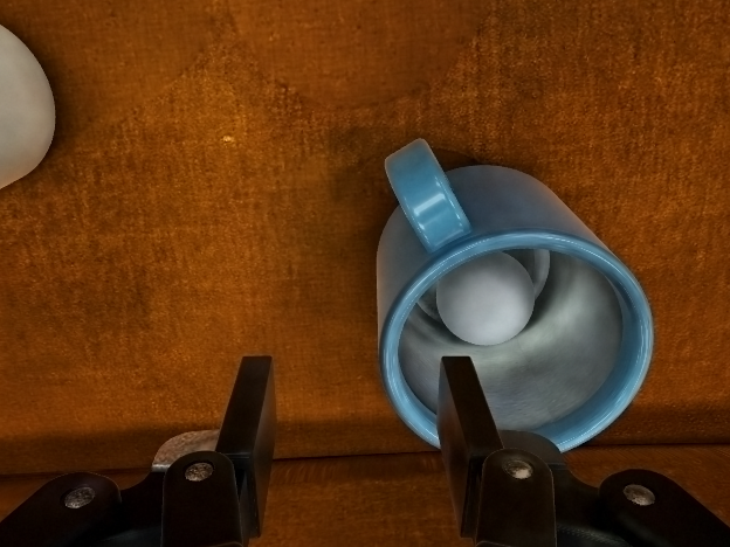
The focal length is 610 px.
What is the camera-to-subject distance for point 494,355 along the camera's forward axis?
0.249 meters

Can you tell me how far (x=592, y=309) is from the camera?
0.710 feet

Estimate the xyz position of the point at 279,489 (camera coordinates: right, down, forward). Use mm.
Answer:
(-37, 93, 257)

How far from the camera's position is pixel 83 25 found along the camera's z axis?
0.769ft

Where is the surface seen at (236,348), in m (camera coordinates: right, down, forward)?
(-0.060, 0.035, 0.282)

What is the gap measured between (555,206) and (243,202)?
12.6 centimetres

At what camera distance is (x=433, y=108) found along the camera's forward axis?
9.40 inches

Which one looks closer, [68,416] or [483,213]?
[483,213]

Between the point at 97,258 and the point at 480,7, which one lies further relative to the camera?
the point at 97,258

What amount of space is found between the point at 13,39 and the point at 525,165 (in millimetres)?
203

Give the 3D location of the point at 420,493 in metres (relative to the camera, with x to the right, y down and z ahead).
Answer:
(0.023, 0.092, 0.251)

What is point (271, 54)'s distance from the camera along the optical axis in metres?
0.235

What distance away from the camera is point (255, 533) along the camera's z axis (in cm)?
11.9

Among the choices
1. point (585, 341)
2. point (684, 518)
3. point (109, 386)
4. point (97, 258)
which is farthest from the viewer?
point (109, 386)

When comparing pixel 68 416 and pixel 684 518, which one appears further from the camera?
pixel 68 416

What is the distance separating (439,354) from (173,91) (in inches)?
5.89

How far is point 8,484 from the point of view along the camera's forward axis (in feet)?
0.949

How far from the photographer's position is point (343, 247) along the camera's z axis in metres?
0.260

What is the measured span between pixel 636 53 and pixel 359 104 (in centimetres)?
10.5

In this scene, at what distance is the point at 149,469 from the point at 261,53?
20.4cm

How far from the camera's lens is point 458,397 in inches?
5.08

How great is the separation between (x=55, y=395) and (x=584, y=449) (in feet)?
0.847

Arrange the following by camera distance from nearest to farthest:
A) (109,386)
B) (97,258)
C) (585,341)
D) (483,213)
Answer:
1. (483,213)
2. (585,341)
3. (97,258)
4. (109,386)
